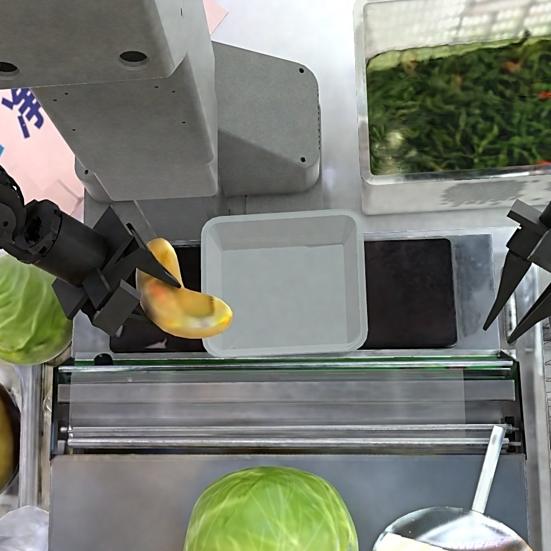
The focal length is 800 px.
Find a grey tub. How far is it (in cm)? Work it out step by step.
Position in the image: (268, 263)
Edges: (201, 287), (365, 279)
Apparent span = √((365 - 201)² + (287 - 279)²) = 164 px
Physical span ≈ 17.5 cm
Distance = focal length · physical span / apparent span = 800 · 17.5 / 164 = 85.4 cm
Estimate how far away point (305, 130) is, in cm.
153.2
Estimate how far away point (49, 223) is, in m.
0.718
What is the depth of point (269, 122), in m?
1.501
